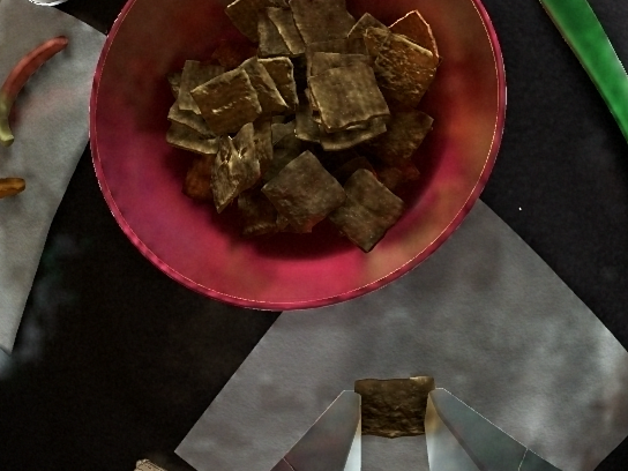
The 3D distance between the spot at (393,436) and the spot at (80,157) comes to 16.2 cm.
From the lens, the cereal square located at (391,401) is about 8.8 cm away.
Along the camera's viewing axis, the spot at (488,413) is 14.2 cm out.
